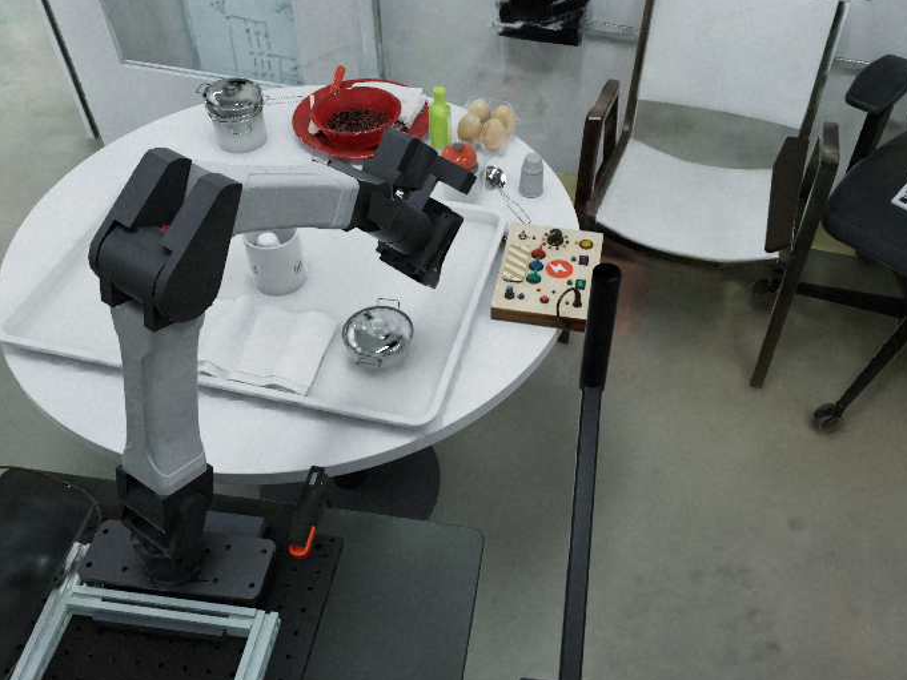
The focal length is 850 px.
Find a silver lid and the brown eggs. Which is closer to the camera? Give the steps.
Silver lid: pixel (376, 328), depth ~ 116.3 cm
Brown eggs: pixel (494, 127), depth ~ 148.6 cm
Comparison: 116.3 < 148.6
Closer to the camera: silver lid
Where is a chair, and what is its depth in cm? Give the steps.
Position in the image: (661, 202)
Edge pixels: (586, 119), (825, 202)
Size in the image = sqrt((825 - 586)**2 + (202 - 119)**2) = 253 px
Actual size ~ 53.8 cm
Depth = focal length * actual size / size in the image = 850 * 53.8 / 253 = 180.8 cm
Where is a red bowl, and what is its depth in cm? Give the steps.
Position in the image: (354, 97)
Edge pixels: (310, 117), (397, 117)
Size in the image = 397 - 310 = 87 px
Actual size ~ 15.6 cm
Depth = focal length * actual size / size in the image = 850 * 15.6 / 87 = 152.4 cm
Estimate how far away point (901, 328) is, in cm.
207.2
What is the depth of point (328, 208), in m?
0.85
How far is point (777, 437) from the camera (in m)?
2.02
